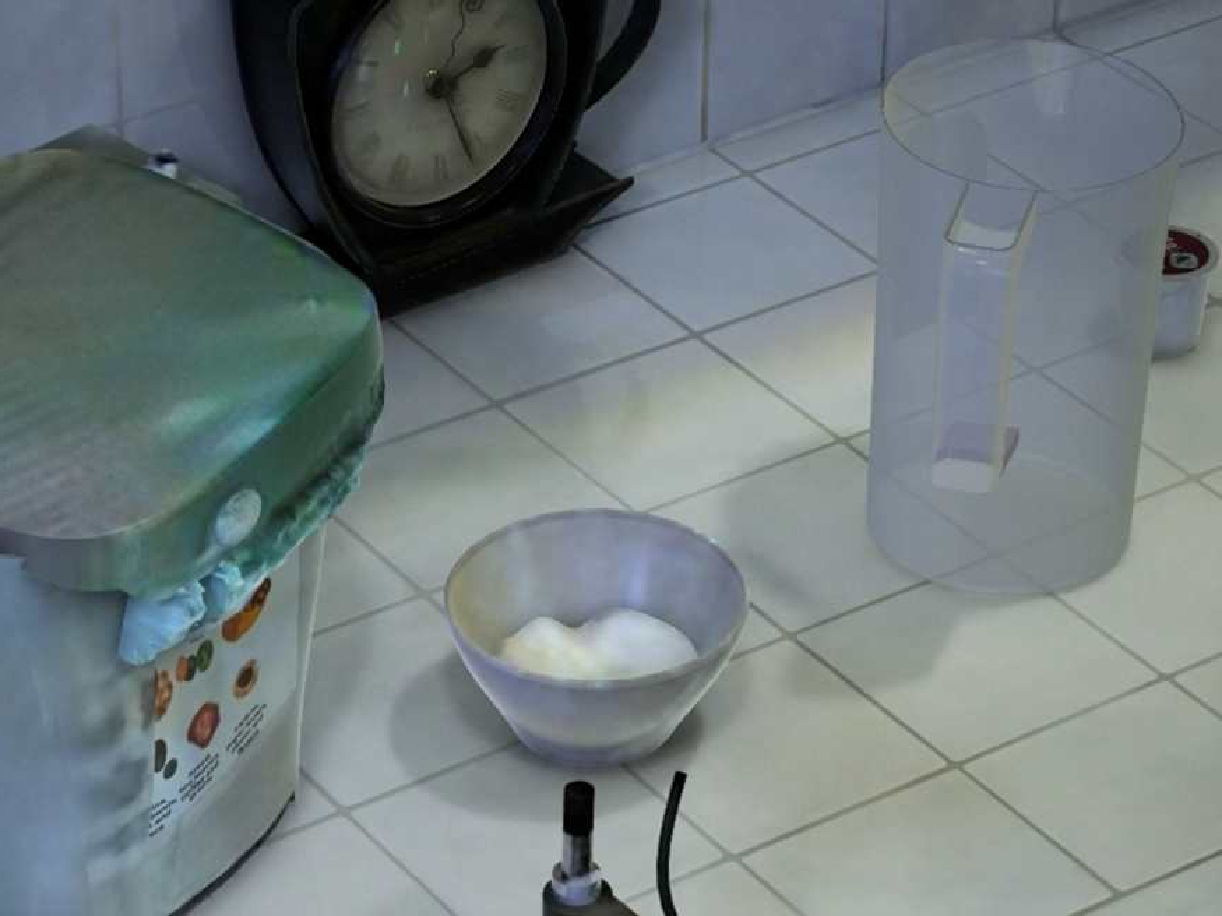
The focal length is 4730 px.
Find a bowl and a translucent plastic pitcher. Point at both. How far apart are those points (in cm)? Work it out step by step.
Bowl: at (521, 613), depth ≈ 196.1 cm
Translucent plastic pitcher: at (976, 151), depth ≈ 203.7 cm
Difference in the image plane ≈ 27.9 cm
Depth difference = 203.7 − 196.1 = 7.6 cm
Distance = √(difference in the image plane² + depth difference²) = √(27.9² + 7.6²) = 28.9 cm
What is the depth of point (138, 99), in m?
2.136
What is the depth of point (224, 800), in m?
1.827
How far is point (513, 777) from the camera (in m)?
1.913
